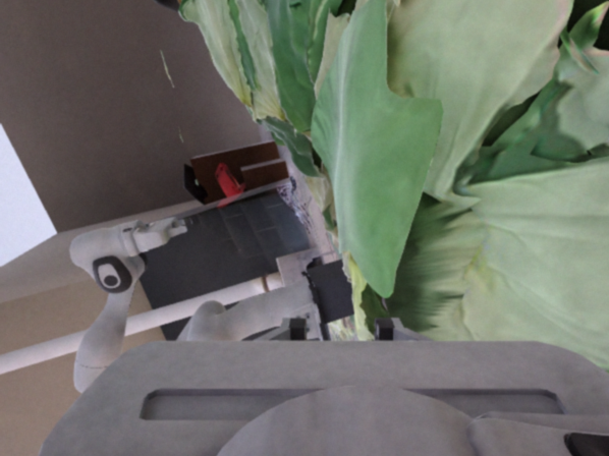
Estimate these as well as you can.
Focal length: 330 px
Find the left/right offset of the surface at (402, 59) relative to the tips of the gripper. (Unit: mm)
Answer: Right: 62 mm.
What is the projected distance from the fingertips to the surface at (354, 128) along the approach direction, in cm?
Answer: 14.9 cm.
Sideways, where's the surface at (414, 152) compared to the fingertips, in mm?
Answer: Right: 52 mm.
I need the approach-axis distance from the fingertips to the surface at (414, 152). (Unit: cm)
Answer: 3.8 cm.
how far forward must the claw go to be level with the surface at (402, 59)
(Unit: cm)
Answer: 13.5 cm.
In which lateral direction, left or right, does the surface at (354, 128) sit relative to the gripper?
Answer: Right.
